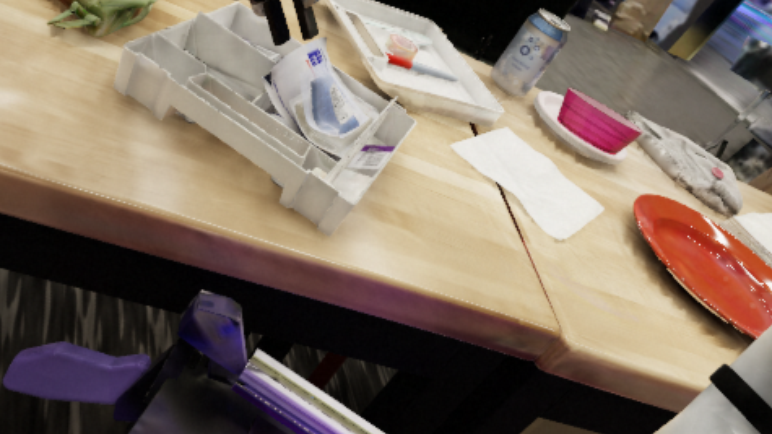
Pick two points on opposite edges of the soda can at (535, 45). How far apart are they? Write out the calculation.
True size ~ 13.5 cm
Edge pixels: (502, 92), (556, 16)
Apparent size = sqrt((556 - 502)**2 + (92 - 16)**2) = 93 px
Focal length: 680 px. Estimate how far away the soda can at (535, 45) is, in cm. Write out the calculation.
Depth = focal length * true size / apparent size = 680 * 13.5 / 93 = 98.7 cm
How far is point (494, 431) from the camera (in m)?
0.695
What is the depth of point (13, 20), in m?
0.576
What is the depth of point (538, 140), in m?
0.940
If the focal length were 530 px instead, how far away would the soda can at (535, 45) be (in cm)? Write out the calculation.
Depth = focal length * true size / apparent size = 530 * 13.5 / 93 = 76.9 cm
